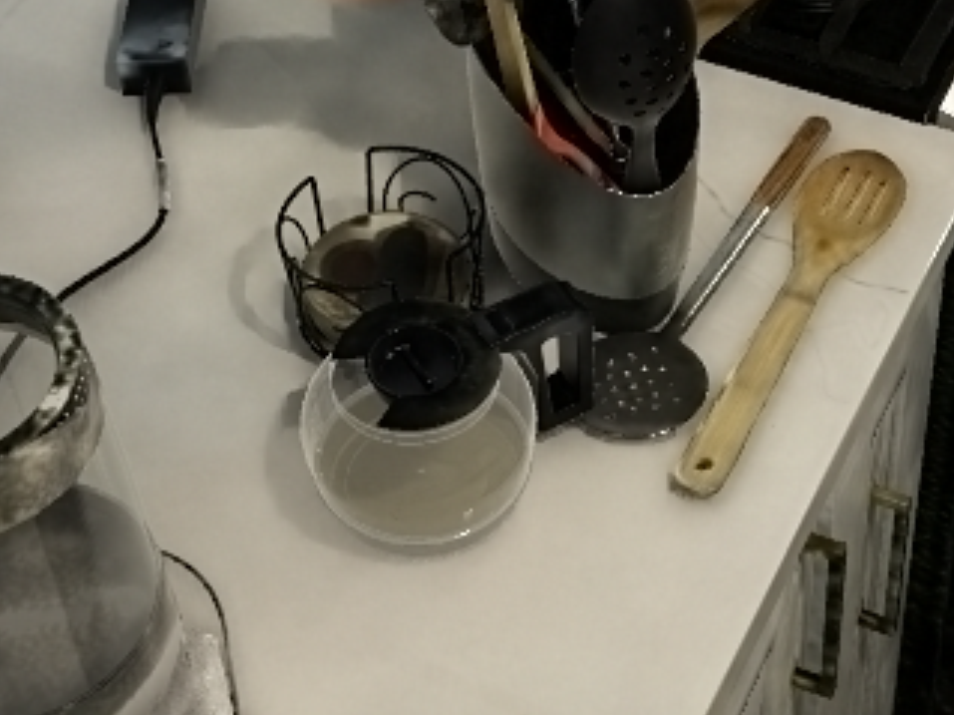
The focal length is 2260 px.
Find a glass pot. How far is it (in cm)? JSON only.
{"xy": [429, 408], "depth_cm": 118.2}
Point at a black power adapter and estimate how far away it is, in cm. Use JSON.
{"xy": [157, 7], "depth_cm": 154.7}
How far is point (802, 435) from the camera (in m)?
1.294
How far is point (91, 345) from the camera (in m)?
1.354
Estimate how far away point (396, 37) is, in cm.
157.0
